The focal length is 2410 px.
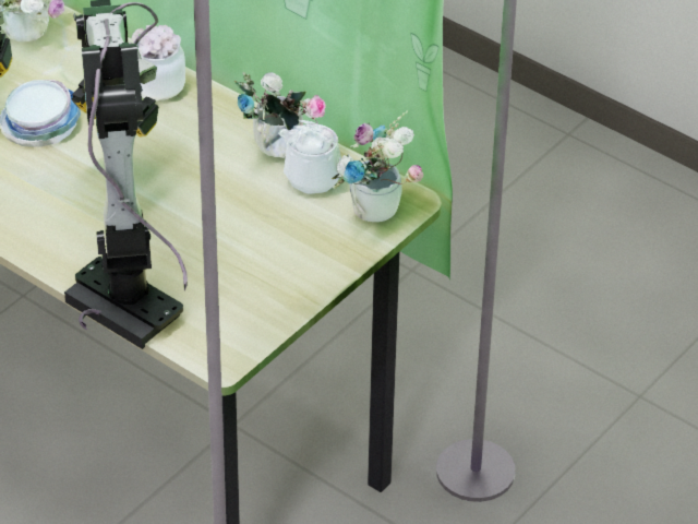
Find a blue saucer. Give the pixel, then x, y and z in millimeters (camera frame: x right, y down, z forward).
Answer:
(74,114), at (-512, -276, 4493)

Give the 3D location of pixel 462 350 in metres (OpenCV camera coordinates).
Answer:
(0.243, 0.189, 5.131)

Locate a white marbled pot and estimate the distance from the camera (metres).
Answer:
[369, 206], 4.287 metres

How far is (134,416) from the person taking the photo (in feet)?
16.336

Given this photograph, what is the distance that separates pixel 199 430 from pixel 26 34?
0.894 meters

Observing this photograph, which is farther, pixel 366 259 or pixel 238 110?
pixel 238 110

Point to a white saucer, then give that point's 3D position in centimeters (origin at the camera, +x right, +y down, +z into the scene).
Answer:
(48, 108), at (-55.8, -28.5, 447.5)

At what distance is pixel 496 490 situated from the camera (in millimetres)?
4828

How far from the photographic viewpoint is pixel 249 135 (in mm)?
4493

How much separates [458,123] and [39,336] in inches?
46.00

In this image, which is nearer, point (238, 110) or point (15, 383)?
point (238, 110)

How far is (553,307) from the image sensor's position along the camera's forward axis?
17.165 feet

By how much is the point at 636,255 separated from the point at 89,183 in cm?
147.8

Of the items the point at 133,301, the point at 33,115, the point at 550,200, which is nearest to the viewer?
the point at 133,301

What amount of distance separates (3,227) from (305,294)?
1.855ft

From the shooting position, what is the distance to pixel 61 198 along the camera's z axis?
14.301 ft

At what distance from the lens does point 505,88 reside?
4.185 meters

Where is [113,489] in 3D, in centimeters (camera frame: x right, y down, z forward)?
(-47.1, 45.6, 483.2)

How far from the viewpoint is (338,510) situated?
4.800m

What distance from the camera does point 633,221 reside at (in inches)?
214.13
